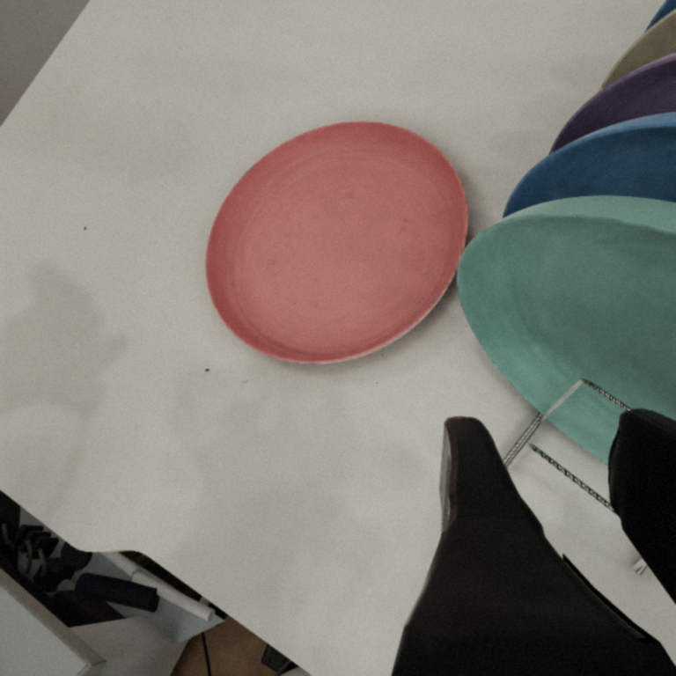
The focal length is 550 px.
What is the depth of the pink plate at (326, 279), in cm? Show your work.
Real size ~ 20.2 cm
Opposite edges: (240, 339), (434, 145)
Size in the image = sqrt((434 - 240)**2 + (339 - 145)**2) = 274 px
Depth = focal length * real size / size in the image = 550 * 20.2 / 274 = 40.5 cm
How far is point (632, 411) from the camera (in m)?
0.11
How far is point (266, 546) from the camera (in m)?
0.36
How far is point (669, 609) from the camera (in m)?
0.28
